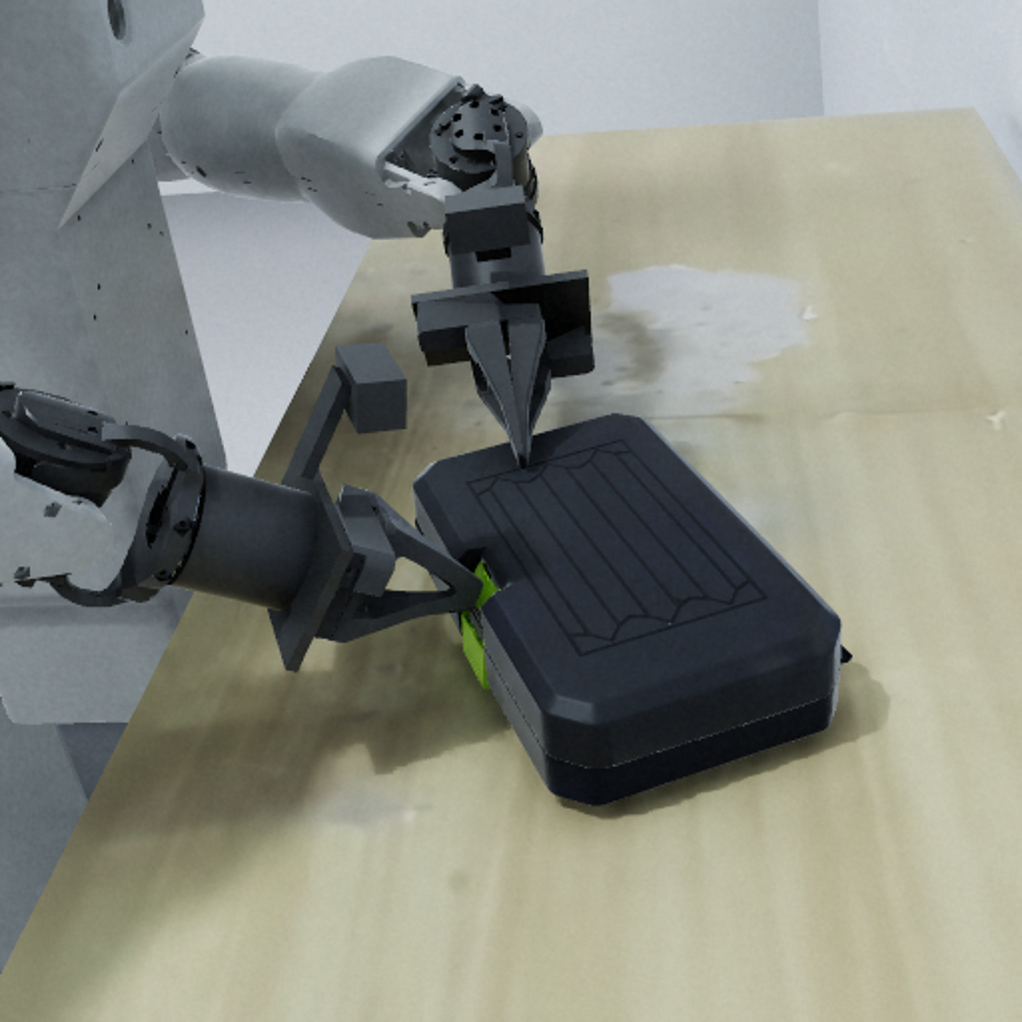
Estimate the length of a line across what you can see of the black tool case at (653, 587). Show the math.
Real size ~ 16.7 cm
Endpoints: (463, 652), (774, 547)
Apparent size = sqrt((774 - 463)**2 + (652 - 547)**2) = 328 px
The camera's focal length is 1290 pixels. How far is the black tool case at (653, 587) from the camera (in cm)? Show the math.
Distance from the camera = focal length * real size / apparent size = 1290 * 16.7 / 328 = 65.7 cm
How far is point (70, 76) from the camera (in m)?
0.692
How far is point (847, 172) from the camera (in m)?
1.248
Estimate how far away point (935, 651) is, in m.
0.663
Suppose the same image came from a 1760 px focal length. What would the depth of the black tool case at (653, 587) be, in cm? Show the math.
Distance from the camera = focal length * real size / apparent size = 1760 * 16.7 / 328 = 89.6 cm
